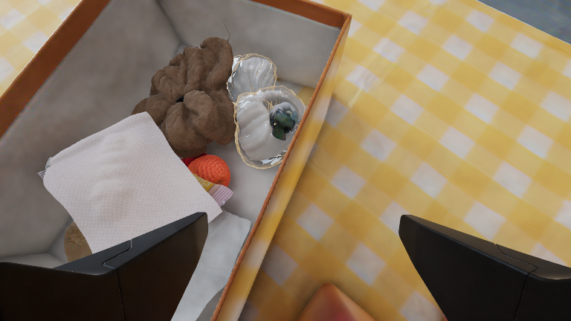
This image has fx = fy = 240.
Camera distance of the spot at (44,210)? -> 226 millimetres
For this image, determine the depth of the brown hair accessory @ (209,113). -> 199 millimetres
How far does the spot at (69,96) lie from the point of view of this shot? -> 211 millimetres
please estimate depth for the spot at (27,163) -> 200 millimetres
what depth is the spot at (408,245) at -> 100 millimetres
The spot at (160,261) is how far from the camera? -> 71 millimetres
